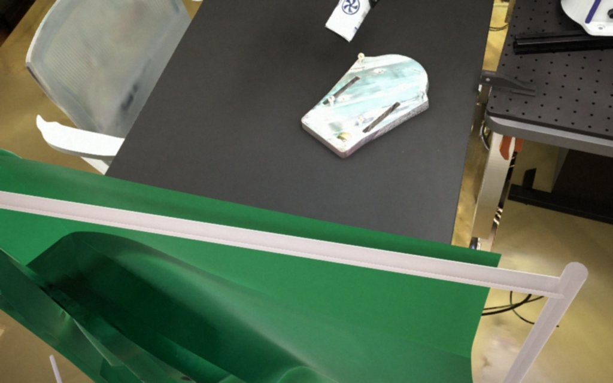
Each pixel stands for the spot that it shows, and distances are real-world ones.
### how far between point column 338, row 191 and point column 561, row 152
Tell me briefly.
Around 1.09 metres, point to point.

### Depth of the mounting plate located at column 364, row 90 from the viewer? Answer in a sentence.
I'd estimate 1.22 metres.

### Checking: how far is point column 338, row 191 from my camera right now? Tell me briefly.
1.11 metres from the camera.

